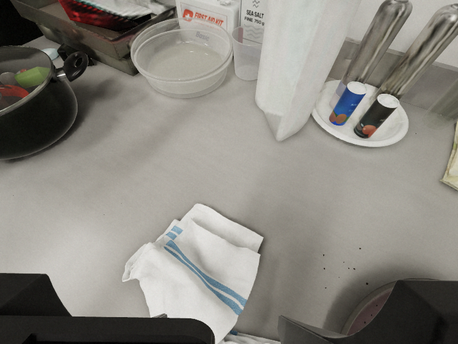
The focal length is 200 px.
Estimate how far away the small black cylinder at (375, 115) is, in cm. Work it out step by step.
Real size ≈ 4.1 cm
Opposite edges: (368, 109), (383, 122)
Apparent size = √((383 - 368)² + (122 - 109)²) = 20 px
Distance from the camera = focal length · real size / apparent size = 200 · 4.1 / 20 = 41.0 cm
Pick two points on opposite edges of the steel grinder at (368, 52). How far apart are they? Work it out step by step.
Real size ≈ 5.0 cm
Opposite edges: (358, 46), (379, 60)
Apparent size = √((379 - 358)² + (60 - 46)²) = 25 px
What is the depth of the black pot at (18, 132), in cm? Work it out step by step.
Real size ≈ 9.4 cm
Opposite edges: (33, 96), (66, 131)
Apparent size = √((66 - 33)² + (131 - 96)²) = 48 px
Distance from the camera = focal length · real size / apparent size = 200 · 9.4 / 48 = 39.2 cm
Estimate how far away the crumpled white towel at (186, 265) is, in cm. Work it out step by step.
Real size ≈ 15.2 cm
Opposite edges: (146, 243), (247, 299)
Apparent size = √((247 - 146)² + (299 - 243)²) = 115 px
Distance from the camera = focal length · real size / apparent size = 200 · 15.2 / 115 = 26.4 cm
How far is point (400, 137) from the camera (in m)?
0.444
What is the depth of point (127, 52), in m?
0.553
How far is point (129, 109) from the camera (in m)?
0.509
